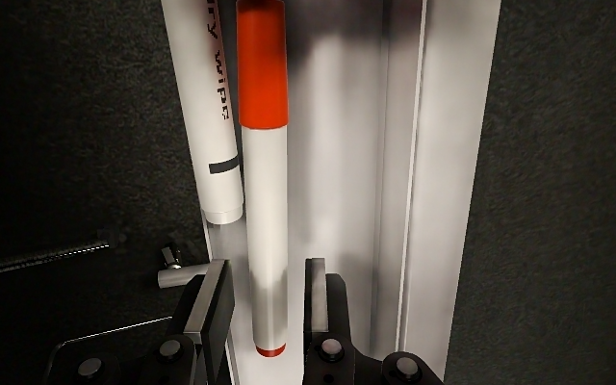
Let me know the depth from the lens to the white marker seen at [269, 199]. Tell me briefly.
Estimated at 5 in.
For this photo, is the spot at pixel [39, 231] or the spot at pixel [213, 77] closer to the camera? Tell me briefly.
the spot at pixel [213, 77]
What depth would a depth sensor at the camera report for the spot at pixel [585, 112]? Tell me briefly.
About 38 in from the camera.
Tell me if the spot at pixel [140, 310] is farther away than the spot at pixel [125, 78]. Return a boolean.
true
